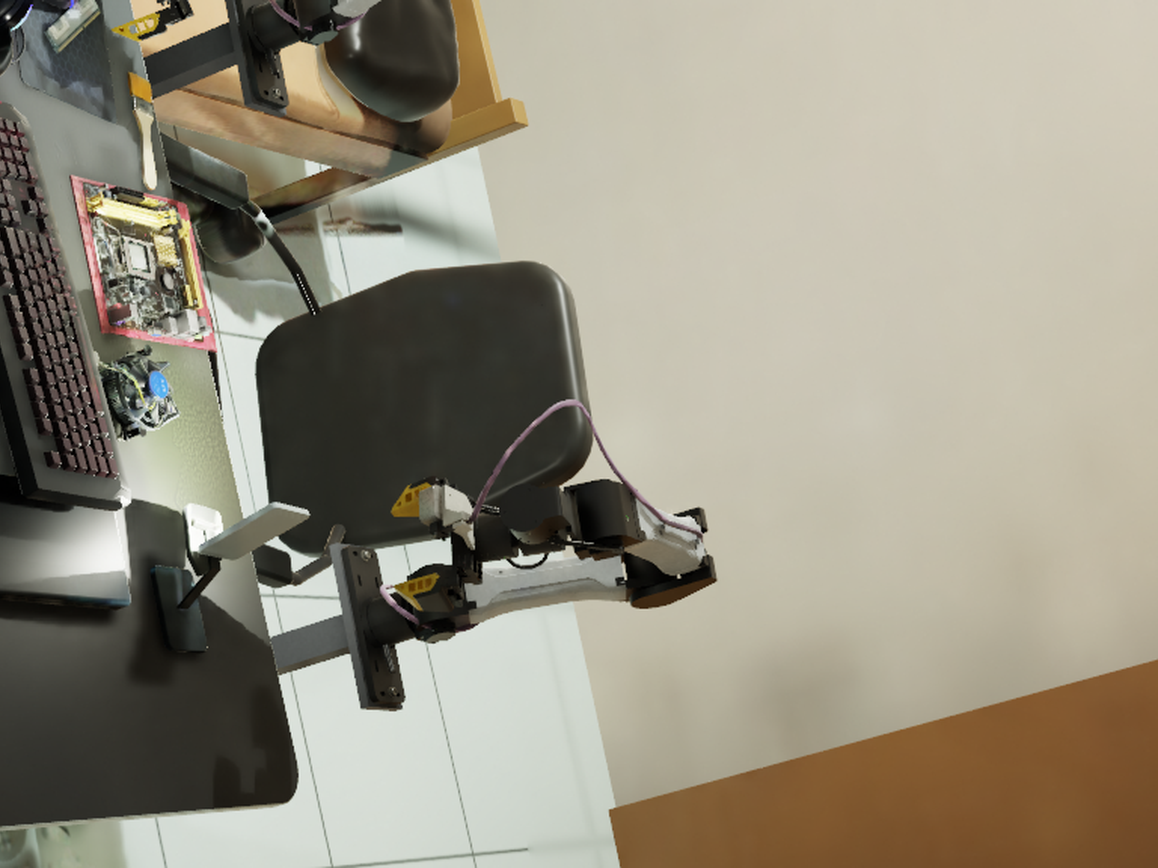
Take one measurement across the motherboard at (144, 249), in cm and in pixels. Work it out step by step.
True span ≈ 18.0 cm
Edges: (133, 190), (162, 335)
Apparent span = sqrt((162 - 133)^2 + (335 - 190)^2) = 148 px
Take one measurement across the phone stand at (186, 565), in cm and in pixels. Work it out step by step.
True span ≈ 16.8 cm
Edges: (172, 650), (197, 505)
Apparent span = sqrt((197 - 172)^2 + (650 - 505)^2) = 147 px
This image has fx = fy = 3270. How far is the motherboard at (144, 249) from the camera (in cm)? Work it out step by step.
Depth = focal length * true span / apparent span = 3270 * 18.0 / 148 = 397.7 cm
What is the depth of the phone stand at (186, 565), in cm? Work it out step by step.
Depth = focal length * true span / apparent span = 3270 * 16.8 / 147 = 373.7 cm
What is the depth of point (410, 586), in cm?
379.2
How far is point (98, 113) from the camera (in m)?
3.903
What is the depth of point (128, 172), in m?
3.928
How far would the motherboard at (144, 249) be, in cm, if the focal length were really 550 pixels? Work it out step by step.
Depth = focal length * true span / apparent span = 550 * 18.0 / 148 = 66.9 cm
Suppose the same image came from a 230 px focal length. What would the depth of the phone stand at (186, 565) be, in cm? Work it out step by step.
Depth = focal length * true span / apparent span = 230 * 16.8 / 147 = 26.3 cm
